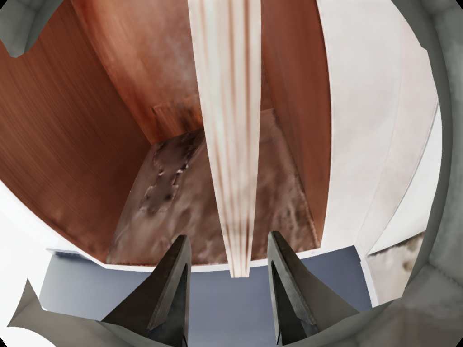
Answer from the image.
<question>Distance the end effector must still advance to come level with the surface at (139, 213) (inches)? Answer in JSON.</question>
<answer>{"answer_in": 5.2}</answer>
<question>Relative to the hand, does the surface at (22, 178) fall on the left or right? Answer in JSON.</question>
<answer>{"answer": "left"}</answer>
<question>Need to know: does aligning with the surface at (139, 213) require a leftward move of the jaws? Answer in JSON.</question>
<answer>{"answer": true}</answer>
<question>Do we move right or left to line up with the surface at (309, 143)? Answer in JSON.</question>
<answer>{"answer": "right"}</answer>
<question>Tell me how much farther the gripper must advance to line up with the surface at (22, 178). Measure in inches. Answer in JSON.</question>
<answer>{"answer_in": 1.9}</answer>
